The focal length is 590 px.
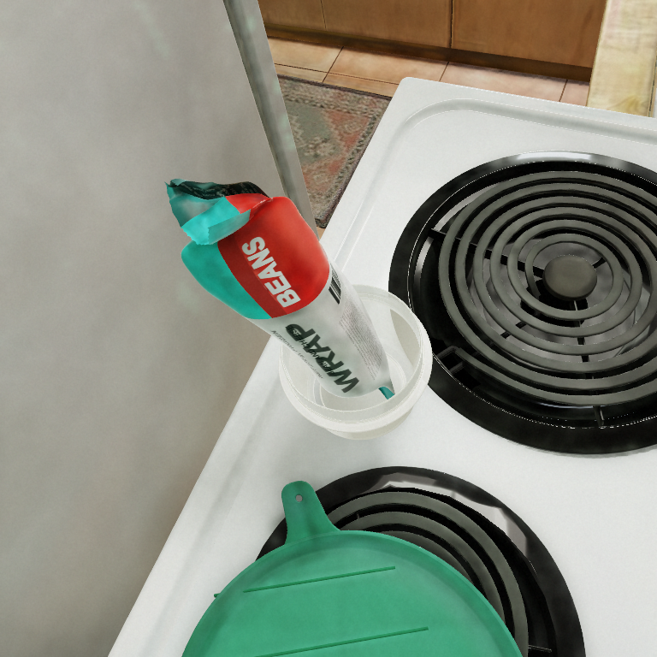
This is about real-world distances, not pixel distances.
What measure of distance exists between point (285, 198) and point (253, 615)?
0.231 meters

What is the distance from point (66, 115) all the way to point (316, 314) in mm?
324

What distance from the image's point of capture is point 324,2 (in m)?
1.757

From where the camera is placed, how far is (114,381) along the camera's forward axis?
0.637 meters

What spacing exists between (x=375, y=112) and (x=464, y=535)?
1569mm

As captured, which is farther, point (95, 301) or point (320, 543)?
point (95, 301)

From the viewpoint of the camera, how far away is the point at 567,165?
0.463 metres

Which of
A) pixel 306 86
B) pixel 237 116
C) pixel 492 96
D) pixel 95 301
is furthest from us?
pixel 306 86

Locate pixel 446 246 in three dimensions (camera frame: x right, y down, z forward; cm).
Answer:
(8.7, -6.1, 43.6)

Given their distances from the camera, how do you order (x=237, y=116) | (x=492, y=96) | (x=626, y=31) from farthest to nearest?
(x=626, y=31), (x=237, y=116), (x=492, y=96)

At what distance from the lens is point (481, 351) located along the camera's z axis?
1.295 feet

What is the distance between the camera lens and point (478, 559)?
333 millimetres

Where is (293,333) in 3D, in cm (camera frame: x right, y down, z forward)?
(-1.7, 0.2, 29.2)

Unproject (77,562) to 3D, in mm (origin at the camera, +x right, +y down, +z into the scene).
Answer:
(-287, 267, 672)

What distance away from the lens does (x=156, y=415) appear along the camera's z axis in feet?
2.415

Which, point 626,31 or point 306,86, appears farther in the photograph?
point 306,86

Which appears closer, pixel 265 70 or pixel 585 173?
pixel 585 173

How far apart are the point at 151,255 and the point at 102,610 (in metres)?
0.467

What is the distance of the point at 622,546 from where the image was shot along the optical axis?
13.39 inches

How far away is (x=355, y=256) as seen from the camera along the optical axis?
455 millimetres

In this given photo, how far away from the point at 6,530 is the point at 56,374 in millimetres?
154

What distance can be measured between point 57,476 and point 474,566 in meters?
0.445

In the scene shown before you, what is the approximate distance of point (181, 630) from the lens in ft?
1.148
